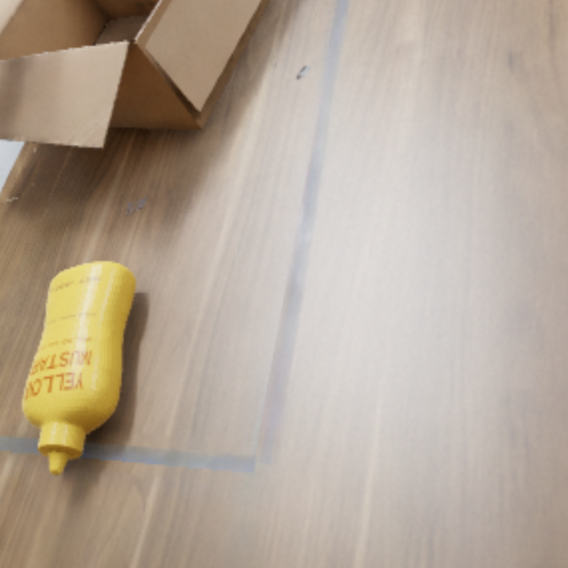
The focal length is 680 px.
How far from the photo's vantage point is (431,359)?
1.629 feet

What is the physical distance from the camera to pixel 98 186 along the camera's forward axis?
783 millimetres

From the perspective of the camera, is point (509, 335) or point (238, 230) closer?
point (509, 335)

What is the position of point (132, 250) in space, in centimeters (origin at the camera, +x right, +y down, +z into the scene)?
(-15.9, -3.6, 69.6)

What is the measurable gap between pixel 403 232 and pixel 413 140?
9.7 cm

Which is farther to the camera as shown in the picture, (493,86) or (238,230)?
(238,230)

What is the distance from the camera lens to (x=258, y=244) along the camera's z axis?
0.623 metres

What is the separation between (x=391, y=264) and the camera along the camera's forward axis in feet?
1.806

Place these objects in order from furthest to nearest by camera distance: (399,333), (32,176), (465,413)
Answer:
(32,176), (399,333), (465,413)

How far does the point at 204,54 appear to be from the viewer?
719mm

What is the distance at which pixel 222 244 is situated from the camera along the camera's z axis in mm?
643

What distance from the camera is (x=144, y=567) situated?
510mm

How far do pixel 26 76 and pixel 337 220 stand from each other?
1.345 feet

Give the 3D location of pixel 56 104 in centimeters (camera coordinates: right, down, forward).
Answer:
(-24.1, -19.1, 68.7)

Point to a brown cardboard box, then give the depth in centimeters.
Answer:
[134,4], 92.6 centimeters

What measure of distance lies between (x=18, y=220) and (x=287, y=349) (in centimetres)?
45.2

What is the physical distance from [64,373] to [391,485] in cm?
27.8

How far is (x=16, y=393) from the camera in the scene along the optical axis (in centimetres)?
66.3
